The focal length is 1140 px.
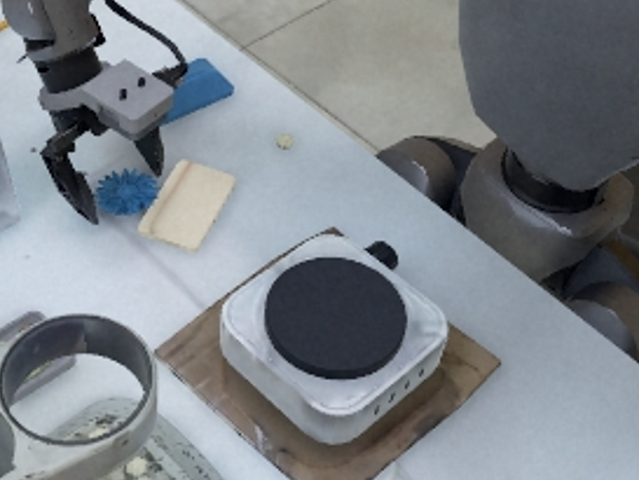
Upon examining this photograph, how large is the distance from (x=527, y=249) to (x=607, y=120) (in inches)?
8.50

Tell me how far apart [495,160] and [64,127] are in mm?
391

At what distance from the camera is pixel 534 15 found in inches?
31.20

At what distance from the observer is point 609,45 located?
2.507 feet

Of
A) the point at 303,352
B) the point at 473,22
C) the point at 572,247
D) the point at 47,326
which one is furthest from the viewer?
the point at 572,247

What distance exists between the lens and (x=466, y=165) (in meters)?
1.10

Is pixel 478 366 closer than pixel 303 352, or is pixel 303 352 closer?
pixel 303 352

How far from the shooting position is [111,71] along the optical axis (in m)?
0.87

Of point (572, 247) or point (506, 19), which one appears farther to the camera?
point (572, 247)

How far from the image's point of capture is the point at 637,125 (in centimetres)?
82.4

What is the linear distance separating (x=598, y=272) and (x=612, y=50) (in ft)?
1.04

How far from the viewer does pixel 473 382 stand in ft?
2.89

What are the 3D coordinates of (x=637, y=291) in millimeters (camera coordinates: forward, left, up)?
(1019, -279, -45)

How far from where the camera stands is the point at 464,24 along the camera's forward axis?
0.90 m

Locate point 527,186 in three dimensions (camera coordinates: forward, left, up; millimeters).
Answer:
(1004, -181, 47)

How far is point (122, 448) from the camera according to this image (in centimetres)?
59.2

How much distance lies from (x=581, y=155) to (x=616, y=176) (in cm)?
16.6
